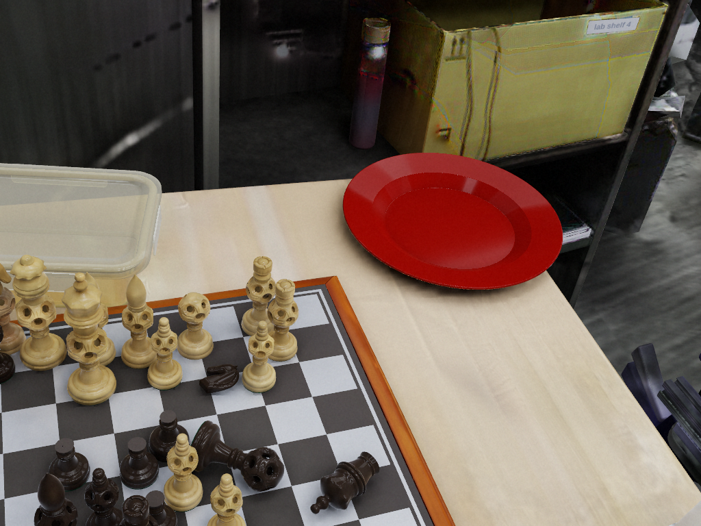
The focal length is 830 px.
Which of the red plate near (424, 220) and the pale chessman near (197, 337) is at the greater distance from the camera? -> the red plate
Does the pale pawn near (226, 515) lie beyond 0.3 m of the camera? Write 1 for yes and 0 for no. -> 1
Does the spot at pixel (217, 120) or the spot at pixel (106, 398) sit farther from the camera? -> the spot at pixel (217, 120)
